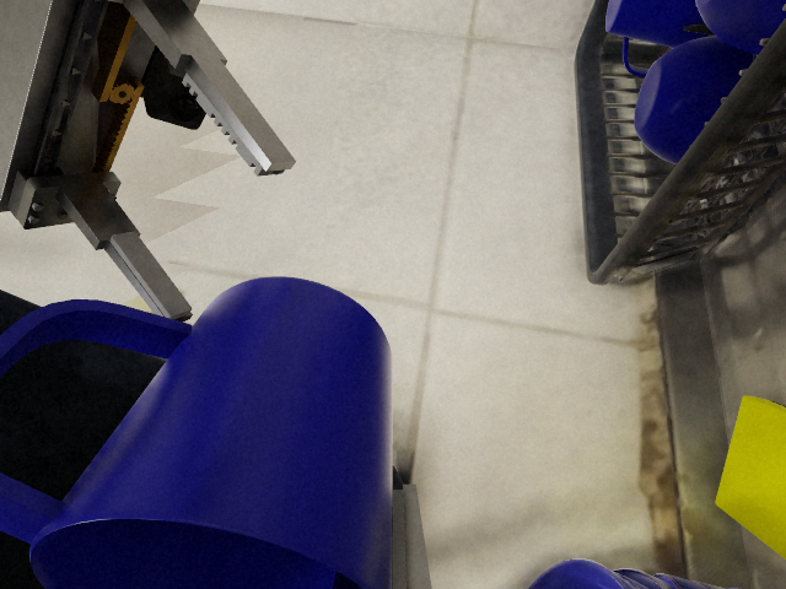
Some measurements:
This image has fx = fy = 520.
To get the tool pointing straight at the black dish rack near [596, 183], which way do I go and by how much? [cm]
Right by 19.1 centimeters and up by 6.1 centimeters.

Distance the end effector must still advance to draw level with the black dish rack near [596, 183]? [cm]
37.2 centimeters.

